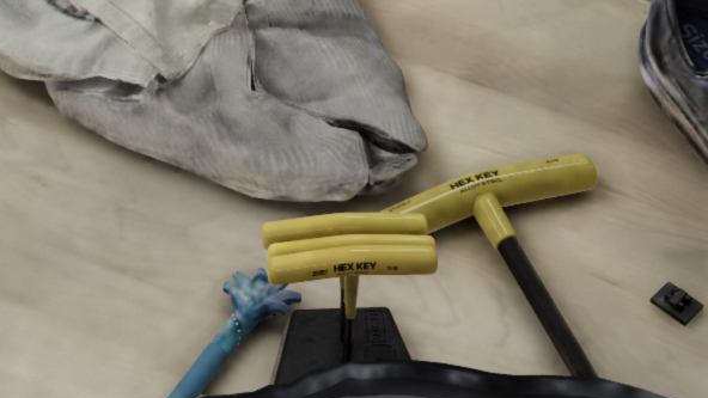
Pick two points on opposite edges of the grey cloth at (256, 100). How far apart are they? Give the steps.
Actual span ≈ 19.9 cm
Endpoints: (54, 100), (408, 100)
Span in the image = 408 − 54 = 354 px
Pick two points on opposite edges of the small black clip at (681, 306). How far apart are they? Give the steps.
Actual span ≈ 2.3 cm
Endpoints: (659, 290), (694, 316)
Span in the image = √((694 − 659)² + (316 − 290)²) = 44 px
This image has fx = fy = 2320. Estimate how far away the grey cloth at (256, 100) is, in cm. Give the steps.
Depth = focal length × actual span ÷ span in the image = 2320 × 19.9 ÷ 354 = 130.4 cm
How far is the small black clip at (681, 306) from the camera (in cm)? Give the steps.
Depth = focal length × actual span ÷ span in the image = 2320 × 2.3 ÷ 44 = 121.3 cm
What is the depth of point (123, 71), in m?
1.290
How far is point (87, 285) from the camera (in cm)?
123.2
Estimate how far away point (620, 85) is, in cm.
132.4
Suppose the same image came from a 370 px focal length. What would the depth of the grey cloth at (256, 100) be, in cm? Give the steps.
Depth = focal length × actual span ÷ span in the image = 370 × 19.9 ÷ 354 = 20.8 cm
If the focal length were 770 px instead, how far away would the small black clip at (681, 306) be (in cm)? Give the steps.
Depth = focal length × actual span ÷ span in the image = 770 × 2.3 ÷ 44 = 40.2 cm
